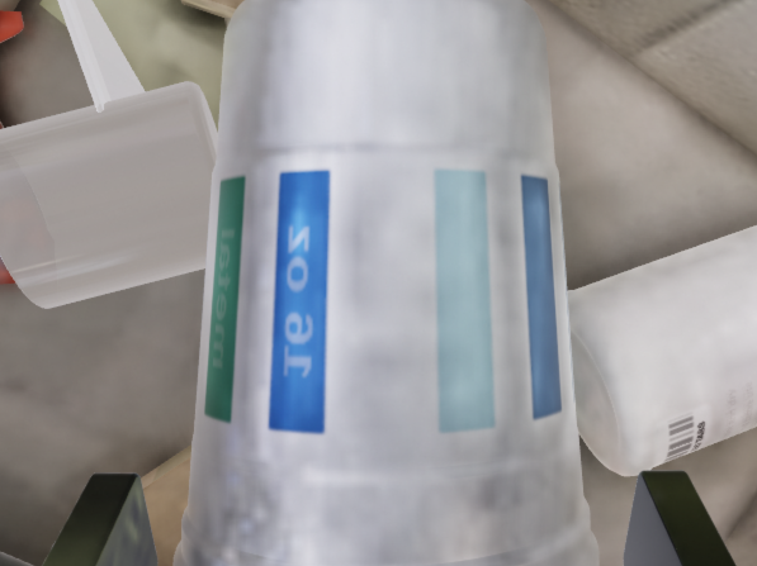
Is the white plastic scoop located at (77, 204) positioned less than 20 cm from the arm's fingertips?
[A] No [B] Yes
B
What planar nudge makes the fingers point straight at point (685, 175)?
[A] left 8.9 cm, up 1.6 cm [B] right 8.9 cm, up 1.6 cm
B
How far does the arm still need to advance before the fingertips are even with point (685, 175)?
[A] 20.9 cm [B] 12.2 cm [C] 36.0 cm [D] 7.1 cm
B
